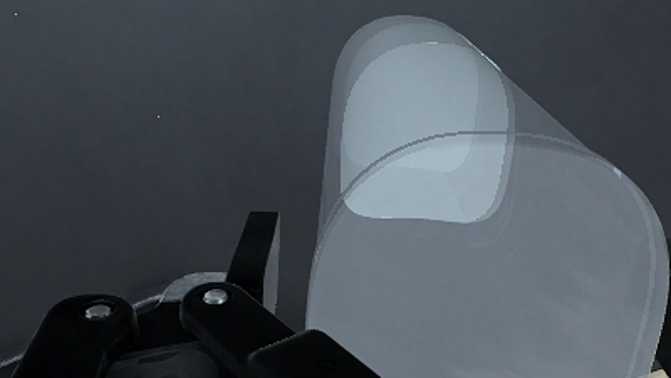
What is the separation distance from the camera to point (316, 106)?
0.337 meters

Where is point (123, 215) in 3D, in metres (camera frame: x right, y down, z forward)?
(-0.119, 0.015, 0.363)

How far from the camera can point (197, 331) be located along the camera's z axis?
10.6 centimetres

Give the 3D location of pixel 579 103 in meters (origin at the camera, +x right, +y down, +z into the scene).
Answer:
(0.125, -0.044, 0.334)

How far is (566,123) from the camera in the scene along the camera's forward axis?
1.108 feet

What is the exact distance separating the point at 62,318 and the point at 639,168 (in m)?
0.320

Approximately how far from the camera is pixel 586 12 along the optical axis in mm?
317

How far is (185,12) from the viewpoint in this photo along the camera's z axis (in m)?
0.321

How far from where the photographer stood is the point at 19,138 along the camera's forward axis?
1.140ft

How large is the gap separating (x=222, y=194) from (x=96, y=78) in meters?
0.088

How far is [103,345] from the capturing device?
3.83 inches

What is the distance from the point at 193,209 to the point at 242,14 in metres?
0.110

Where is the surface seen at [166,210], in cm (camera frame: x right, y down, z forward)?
(-9.4, 1.2, 36.1)

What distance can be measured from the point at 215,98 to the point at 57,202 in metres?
0.110

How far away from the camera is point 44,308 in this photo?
386mm

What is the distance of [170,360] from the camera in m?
0.107
